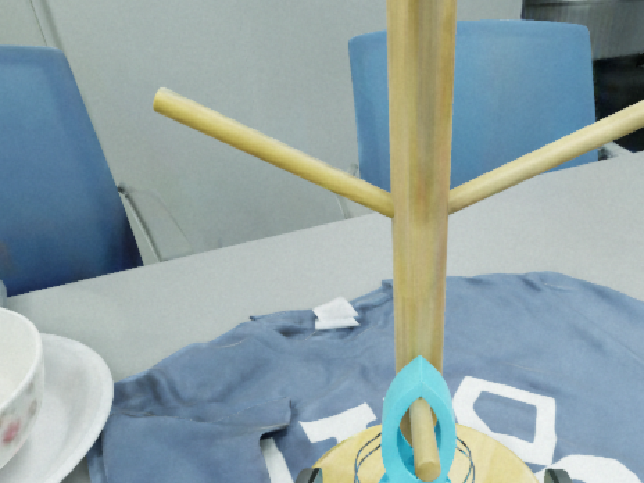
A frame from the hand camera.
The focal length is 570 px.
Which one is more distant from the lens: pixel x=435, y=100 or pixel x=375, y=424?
pixel x=375, y=424

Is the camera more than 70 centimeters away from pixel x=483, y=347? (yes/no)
no

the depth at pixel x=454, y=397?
42.3 centimeters

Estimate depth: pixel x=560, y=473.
15.0 centimeters

